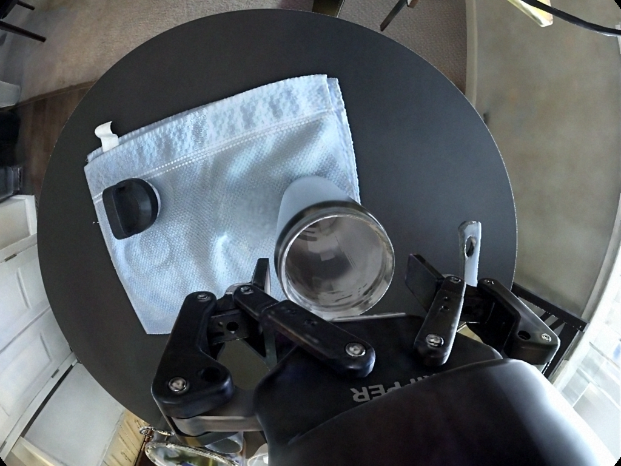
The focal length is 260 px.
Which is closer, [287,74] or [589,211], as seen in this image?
[287,74]

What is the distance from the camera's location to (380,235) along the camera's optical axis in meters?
0.162

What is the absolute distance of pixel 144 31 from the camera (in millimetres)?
813

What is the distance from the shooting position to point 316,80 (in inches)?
12.17

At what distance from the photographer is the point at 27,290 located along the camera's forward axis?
0.930 metres

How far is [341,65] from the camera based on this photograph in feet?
1.025

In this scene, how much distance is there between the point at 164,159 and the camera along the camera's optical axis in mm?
324

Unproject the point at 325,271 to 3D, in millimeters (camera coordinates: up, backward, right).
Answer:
(-37, -249, 15)

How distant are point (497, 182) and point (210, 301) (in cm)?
48.0

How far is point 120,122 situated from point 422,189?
47.7 cm

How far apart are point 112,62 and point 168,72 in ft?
3.653

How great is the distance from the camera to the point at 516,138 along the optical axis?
0.735 metres

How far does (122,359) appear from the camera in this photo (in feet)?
1.416

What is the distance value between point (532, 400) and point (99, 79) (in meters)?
0.528

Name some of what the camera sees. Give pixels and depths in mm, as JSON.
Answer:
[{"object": "gray frying pan", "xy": [473, 254], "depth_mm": 308}, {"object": "black lid", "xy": [128, 209], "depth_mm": 290}]

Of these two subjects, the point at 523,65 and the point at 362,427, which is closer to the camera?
the point at 362,427

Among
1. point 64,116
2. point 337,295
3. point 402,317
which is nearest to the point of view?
point 402,317

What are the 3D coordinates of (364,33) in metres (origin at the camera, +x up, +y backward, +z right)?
(0.287, -0.298, 0.078)
